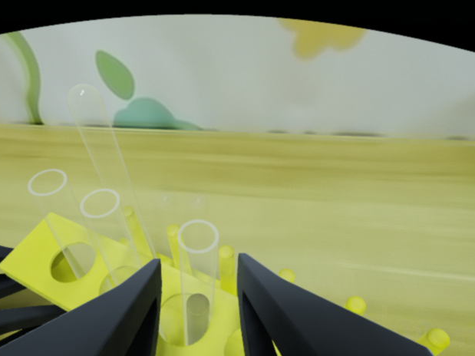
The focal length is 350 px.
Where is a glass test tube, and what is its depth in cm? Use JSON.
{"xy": [192, 262], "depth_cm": 11.0}
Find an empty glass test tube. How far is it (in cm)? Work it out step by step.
Location: (103, 206)
Edge pixels: (95, 242), (128, 227)
Size in the image = √((128 - 95)² + (242 - 227)²) = 36 px
Actual size ≈ 1.3 cm
Distance from the camera = focal length · actual size / size in the image = 350 · 1.3 / 36 = 12.6 cm
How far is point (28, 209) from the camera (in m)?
0.32
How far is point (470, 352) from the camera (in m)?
0.21
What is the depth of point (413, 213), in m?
0.28
